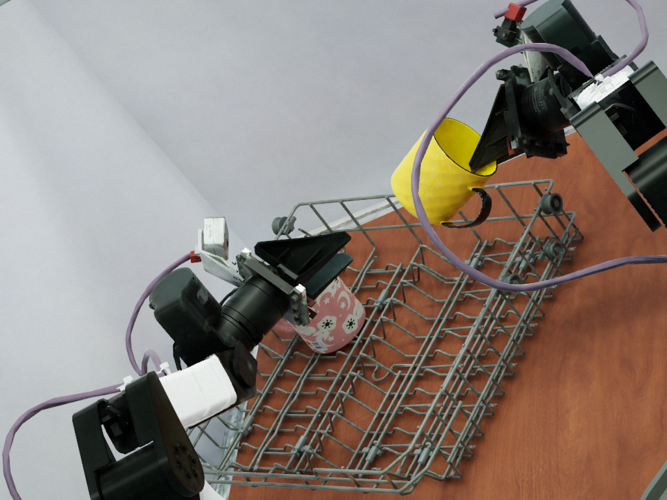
The grey wire dish rack near (286,224) to point (666,427), how far (metres)?
0.7

I need to know if the grey wire dish rack near (286,224) is closer than 4 meters to the camera.
Yes

please estimate depth for point (338,120)
In metres, please.
2.7

